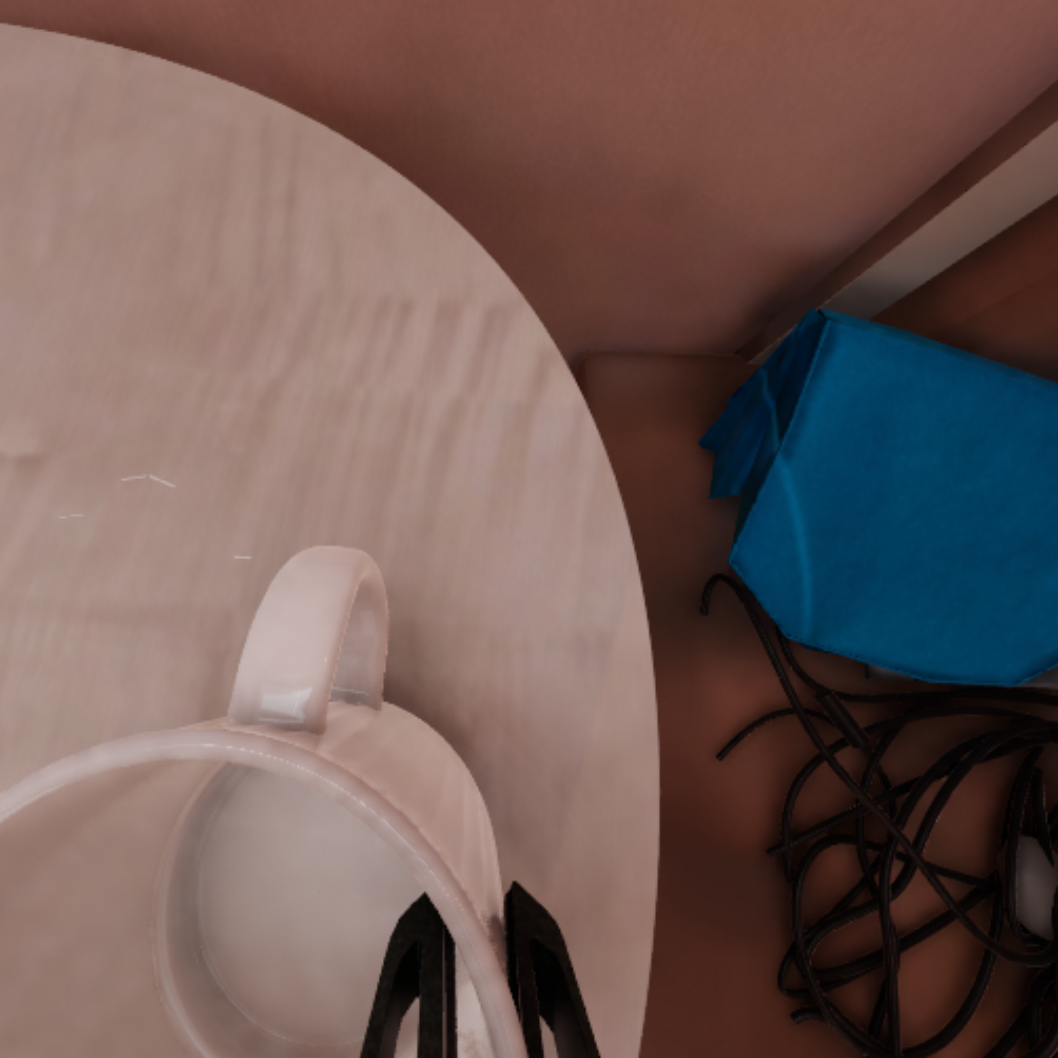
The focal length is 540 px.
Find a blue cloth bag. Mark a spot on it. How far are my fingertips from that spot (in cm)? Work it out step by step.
Where the fingertips would meet: at (490, 923), depth ≈ 8.7 cm
Blue cloth bag: at (964, 540), depth ≈ 39.5 cm
Forward = object depth - fingertip depth = 39.5 - 8.7 = 30.8 cm
Right of the fingertips ≈ 36.5 cm
Down from the fingertips ≈ -2.5 cm
Distance = √(forward² + right² + down²) = √(30.8² + 36.5² + (-2.5)²) = 47.8 cm
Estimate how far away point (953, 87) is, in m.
0.29
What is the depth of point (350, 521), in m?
0.19
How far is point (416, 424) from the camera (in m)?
0.20
